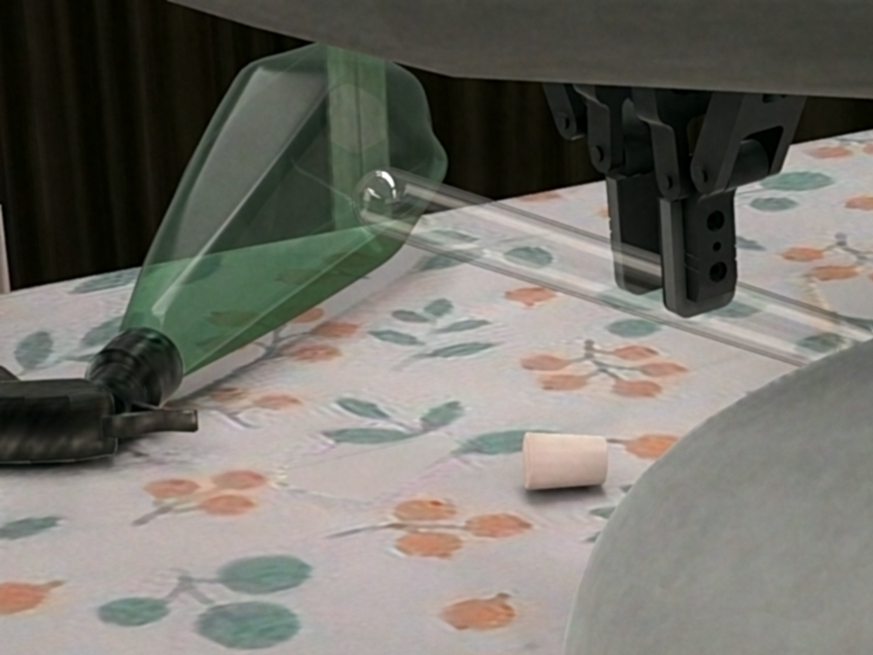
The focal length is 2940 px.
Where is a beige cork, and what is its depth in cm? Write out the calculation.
Position in the image: (548, 458)
Edges: (522, 460), (607, 460)
Size in the image = 607 - 522 = 85 px
Actual size ≈ 3.0 cm
Distance from the camera = focal length × actual size / size in the image = 2940 × 3.0 / 85 = 103.8 cm
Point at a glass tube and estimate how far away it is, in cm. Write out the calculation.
Position in the image: (519, 234)
Edges: (602, 305), (622, 243)
Size in the image = √((622 - 602)² + (305 - 243)²) = 65 px
Actual size ≈ 1.9 cm
Distance from the camera = focal length × actual size / size in the image = 2940 × 1.9 / 65 = 85.9 cm
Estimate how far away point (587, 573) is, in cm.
37.4
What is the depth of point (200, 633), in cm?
89.9
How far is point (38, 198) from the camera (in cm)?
144.0
